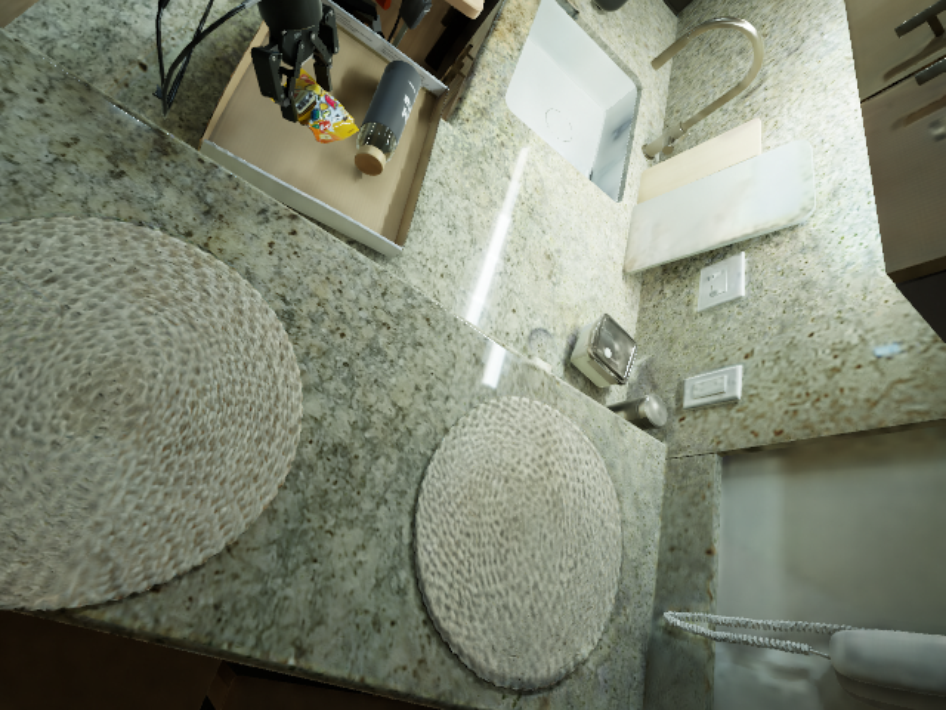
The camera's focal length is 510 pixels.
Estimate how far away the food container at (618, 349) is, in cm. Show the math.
Actual size ≈ 13.5 cm
Opposite edges: (582, 330), (628, 377)
Size in pixels = √((628 − 582)² + (377 − 330)²) = 66 px
Depth = focal length × actual size / size in pixels = 510 × 13.5 / 66 = 104.3 cm
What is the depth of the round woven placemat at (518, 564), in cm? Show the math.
Actual size ≈ 39.5 cm
Opposite edges: (518, 396), (518, 688)
Size in pixels = 688 − 396 = 292 px
Depth = focal length × actual size / size in pixels = 510 × 39.5 / 292 = 69.0 cm
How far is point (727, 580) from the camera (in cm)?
79.0
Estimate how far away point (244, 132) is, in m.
0.789
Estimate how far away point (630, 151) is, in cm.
144.2
